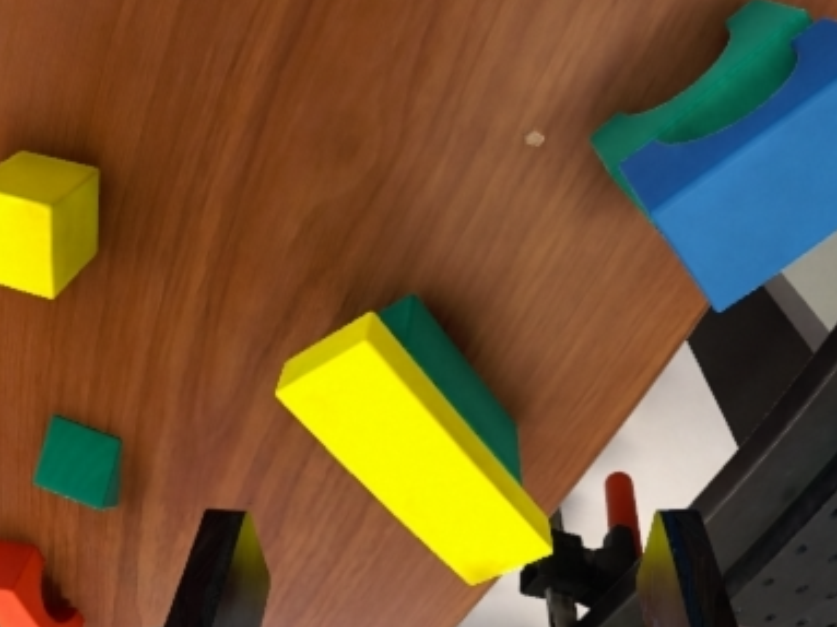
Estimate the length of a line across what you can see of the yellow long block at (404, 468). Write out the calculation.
Actual size ≈ 3.1 cm
Endpoints: (373, 495), (462, 420)
Size in pixels = √((462 − 373)² + (495 − 420)²) = 116 px
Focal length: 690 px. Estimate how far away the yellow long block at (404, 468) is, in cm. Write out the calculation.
Distance = focal length × actual size ÷ size in pixels = 690 × 3.1 ÷ 116 = 18.4 cm
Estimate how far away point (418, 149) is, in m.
0.180
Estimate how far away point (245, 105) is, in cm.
17.3
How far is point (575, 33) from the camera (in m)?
0.164
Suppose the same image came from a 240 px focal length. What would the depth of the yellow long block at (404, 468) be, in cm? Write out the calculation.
Distance = focal length × actual size ÷ size in pixels = 240 × 3.1 ÷ 116 = 6.4 cm
